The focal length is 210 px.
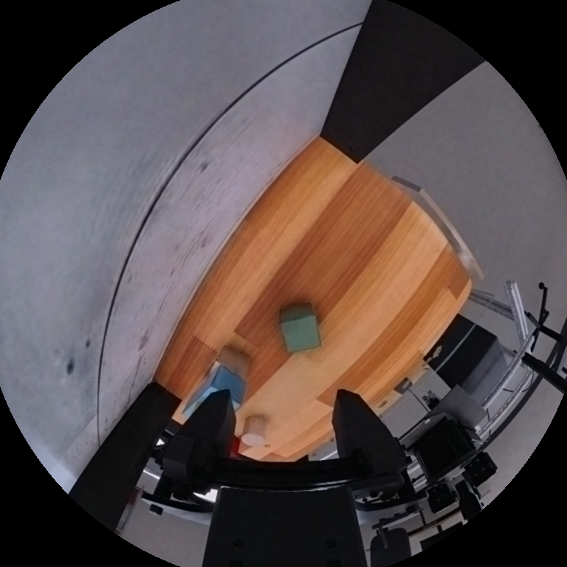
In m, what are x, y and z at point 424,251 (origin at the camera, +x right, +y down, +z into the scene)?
(0.138, -0.031, 0.169)

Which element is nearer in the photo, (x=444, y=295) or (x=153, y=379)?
(x=444, y=295)

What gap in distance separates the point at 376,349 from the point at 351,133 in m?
0.198

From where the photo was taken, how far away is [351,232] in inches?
6.57

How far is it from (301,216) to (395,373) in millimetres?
201

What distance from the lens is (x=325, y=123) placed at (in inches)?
4.83

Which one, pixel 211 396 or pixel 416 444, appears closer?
pixel 211 396

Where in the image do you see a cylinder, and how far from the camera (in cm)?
(252, 423), 20.4 cm

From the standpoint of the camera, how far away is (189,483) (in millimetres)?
42

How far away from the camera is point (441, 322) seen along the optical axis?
18.7cm

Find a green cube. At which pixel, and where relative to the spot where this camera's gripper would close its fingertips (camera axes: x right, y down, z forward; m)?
(303, 337), offset (0.015, -0.022, 0.062)

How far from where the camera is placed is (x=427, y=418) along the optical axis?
0.673ft

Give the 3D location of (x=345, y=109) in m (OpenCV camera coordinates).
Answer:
(0.039, -0.108, 0.093)

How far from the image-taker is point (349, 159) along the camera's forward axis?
0.151m

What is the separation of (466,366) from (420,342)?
0.308 metres

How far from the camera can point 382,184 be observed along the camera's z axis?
156mm

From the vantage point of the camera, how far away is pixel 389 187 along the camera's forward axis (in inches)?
6.15

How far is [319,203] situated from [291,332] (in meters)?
0.107

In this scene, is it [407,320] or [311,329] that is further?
[407,320]
